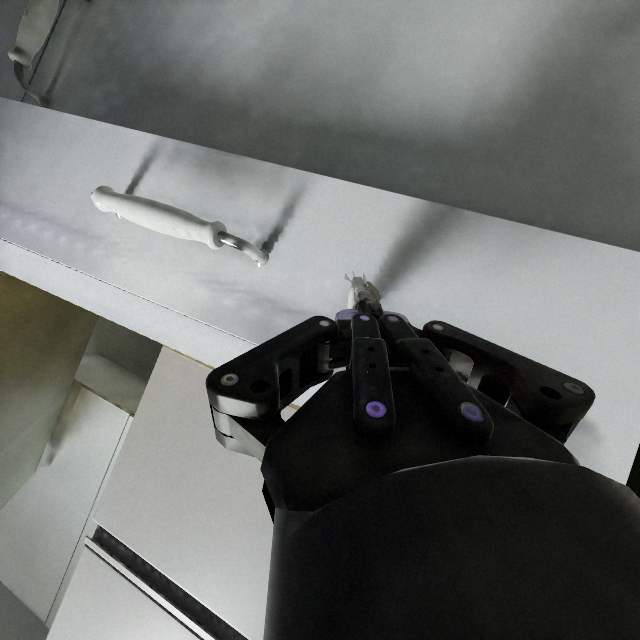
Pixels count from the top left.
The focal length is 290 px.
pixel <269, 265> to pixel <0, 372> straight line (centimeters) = 68.9
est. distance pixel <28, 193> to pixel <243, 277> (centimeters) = 22.7
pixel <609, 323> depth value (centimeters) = 15.6
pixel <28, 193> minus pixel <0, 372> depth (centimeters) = -29.7
